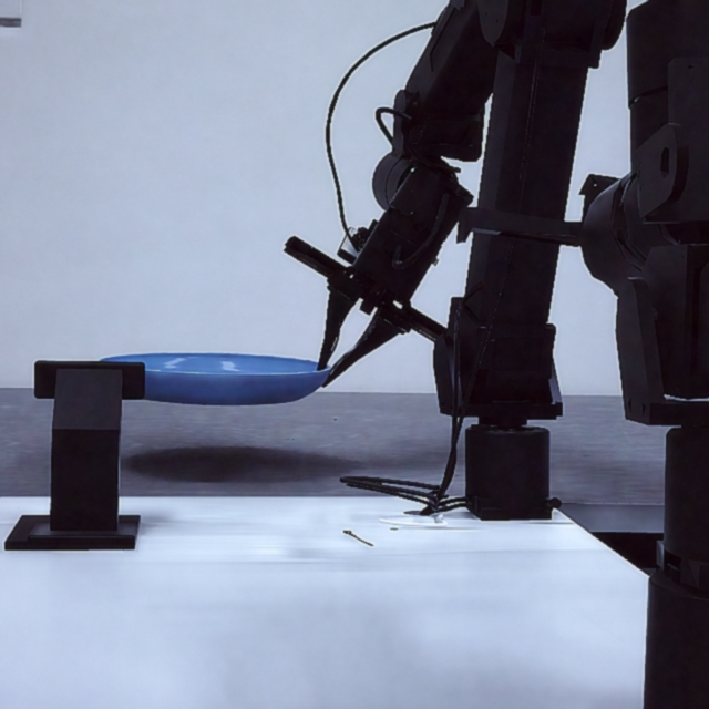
### Looking at this photo, what's the depth of the blue plate at 254,378, in cm? Just the number.
121.9

### What is the true 3D distance from the spot at pixel 656,390 to the spot at pixel 116,40, in cm? Just the number.
142.8

### What's the straight distance from the spot at pixel 584,187 over to the blue plate at 254,378, in cm? Just the number.
49.7

### What is the direct line distance between the spot at pixel 280,186 and the spot at pixel 389,636, in cm? Just the number.
123.6

